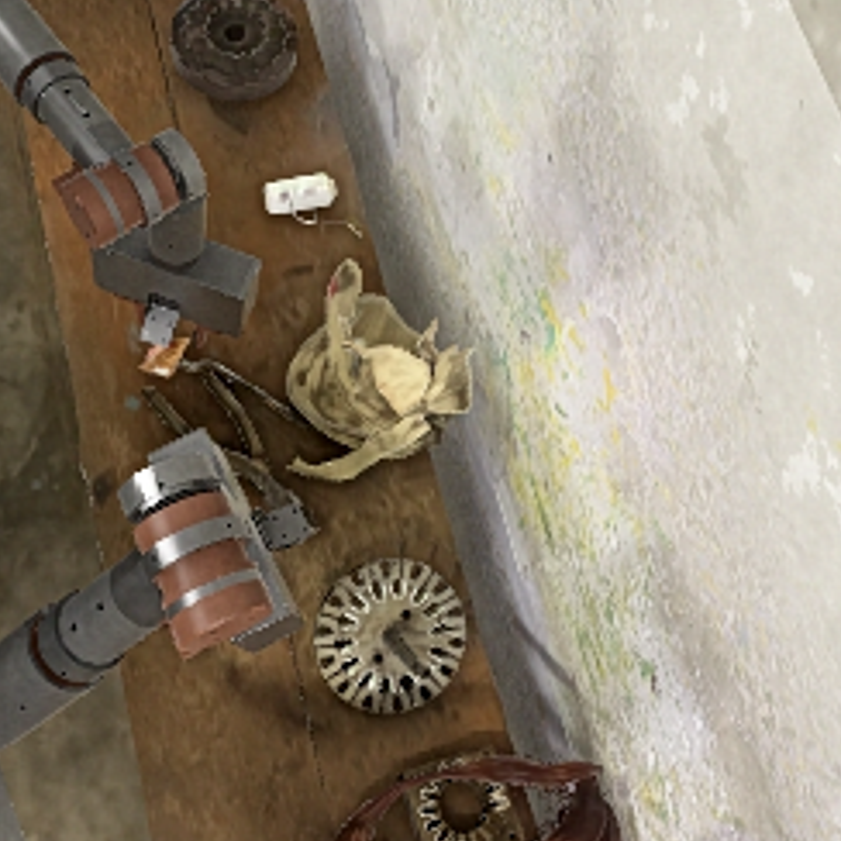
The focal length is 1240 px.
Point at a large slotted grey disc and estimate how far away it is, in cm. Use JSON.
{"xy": [408, 660], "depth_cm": 102.9}
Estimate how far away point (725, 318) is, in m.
0.839
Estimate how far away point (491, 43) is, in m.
1.157
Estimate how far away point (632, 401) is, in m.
0.983
